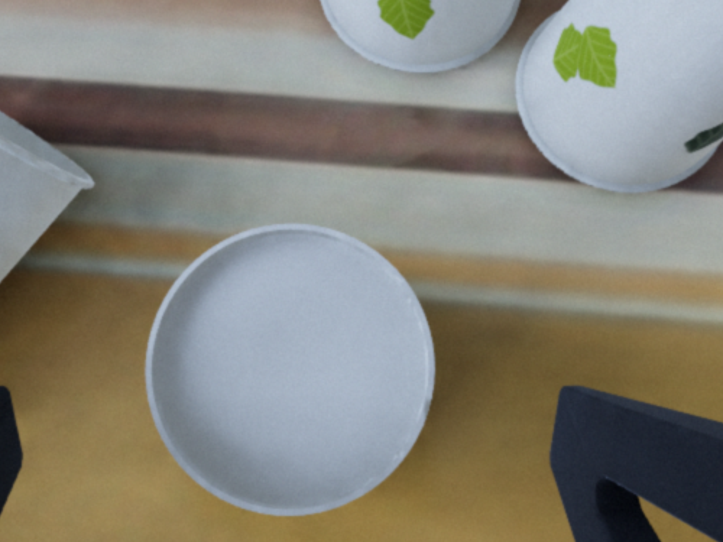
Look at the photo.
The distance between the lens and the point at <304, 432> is 10 cm.
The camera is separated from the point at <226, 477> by 10 cm.
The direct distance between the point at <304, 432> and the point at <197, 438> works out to 2 cm.
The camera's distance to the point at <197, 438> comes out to 10 cm.
